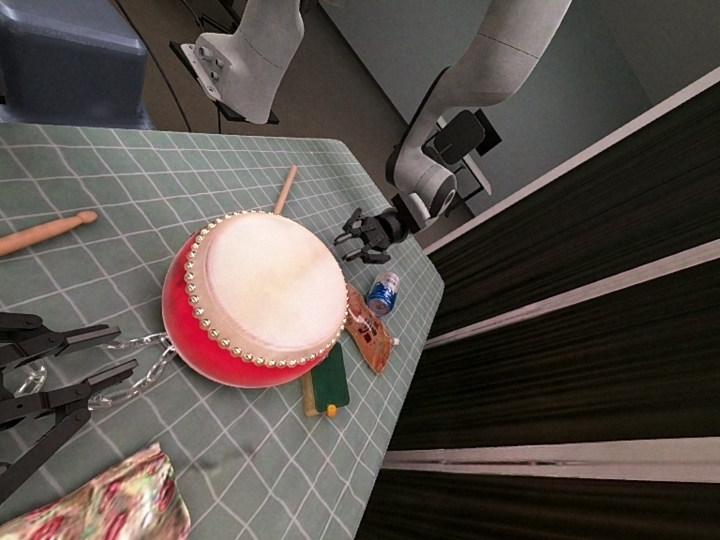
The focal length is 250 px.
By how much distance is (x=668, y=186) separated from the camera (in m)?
0.741

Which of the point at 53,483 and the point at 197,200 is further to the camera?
the point at 197,200

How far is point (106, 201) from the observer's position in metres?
0.339

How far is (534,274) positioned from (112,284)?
1.160 m

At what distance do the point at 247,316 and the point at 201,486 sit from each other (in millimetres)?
199

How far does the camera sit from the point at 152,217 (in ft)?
1.212

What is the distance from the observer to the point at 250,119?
62.1cm

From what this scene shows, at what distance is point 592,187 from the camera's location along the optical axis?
87.4cm

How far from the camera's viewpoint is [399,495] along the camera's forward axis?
2.464ft

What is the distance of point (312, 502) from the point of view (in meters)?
0.340

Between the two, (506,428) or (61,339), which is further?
(506,428)

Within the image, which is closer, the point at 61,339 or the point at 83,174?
the point at 61,339

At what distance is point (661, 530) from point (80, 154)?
1058mm

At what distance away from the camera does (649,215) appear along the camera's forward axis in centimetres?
75.9

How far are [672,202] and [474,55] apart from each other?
81.6 centimetres

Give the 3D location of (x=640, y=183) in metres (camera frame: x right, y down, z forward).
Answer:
(0.886, -0.274, 0.786)

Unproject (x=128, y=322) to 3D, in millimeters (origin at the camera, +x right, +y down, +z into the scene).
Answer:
(-276, 62, 298)

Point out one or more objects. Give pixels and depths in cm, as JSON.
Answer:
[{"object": "clear plastic chain", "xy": [115, 344], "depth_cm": 27.5}, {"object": "wooden drumstick", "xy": [20, 243], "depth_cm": 25.8}, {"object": "red drum", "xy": [254, 266], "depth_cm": 29.5}]
